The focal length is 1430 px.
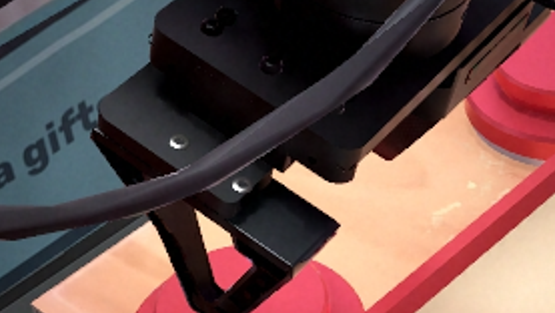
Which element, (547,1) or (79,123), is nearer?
(547,1)

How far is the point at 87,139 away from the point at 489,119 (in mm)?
229

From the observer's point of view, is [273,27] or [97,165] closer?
[273,27]

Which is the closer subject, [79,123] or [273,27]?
[273,27]

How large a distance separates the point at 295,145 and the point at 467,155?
31.5 cm

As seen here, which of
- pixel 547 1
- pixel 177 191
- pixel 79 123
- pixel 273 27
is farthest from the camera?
pixel 79 123

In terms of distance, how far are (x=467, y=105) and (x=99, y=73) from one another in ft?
0.668

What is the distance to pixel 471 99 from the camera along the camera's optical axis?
65.8cm

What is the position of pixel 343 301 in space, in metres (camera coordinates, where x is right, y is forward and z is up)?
(0.026, 0.564, -0.057)

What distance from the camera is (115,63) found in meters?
0.756

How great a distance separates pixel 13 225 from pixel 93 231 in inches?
21.35

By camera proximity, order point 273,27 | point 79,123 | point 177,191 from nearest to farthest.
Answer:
point 177,191
point 273,27
point 79,123

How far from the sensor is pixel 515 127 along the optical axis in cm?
63.8

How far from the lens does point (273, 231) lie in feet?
1.171

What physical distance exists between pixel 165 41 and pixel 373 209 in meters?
0.287

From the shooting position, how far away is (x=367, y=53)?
244 mm

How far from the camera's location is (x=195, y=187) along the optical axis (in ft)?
0.796

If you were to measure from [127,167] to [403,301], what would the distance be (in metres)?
0.158

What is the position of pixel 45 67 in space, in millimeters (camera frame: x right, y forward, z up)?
(-118, 721, 45)

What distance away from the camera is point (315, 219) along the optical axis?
0.362 meters

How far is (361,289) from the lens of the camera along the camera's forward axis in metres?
0.595

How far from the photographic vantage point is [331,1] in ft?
1.150

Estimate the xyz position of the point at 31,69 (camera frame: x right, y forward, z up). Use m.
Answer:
(-0.124, 0.715, 0.044)
